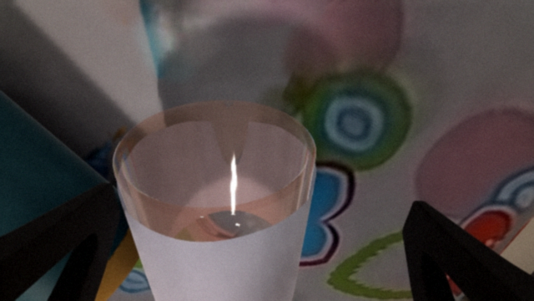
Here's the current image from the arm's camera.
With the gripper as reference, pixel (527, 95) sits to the right.
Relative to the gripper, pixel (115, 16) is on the left.
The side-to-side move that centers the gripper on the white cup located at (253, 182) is 0.7 cm to the left.
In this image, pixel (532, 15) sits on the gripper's right.
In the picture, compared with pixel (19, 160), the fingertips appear lower.
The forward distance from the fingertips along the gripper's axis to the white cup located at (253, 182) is 5.0 cm.
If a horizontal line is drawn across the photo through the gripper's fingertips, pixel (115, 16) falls above it.
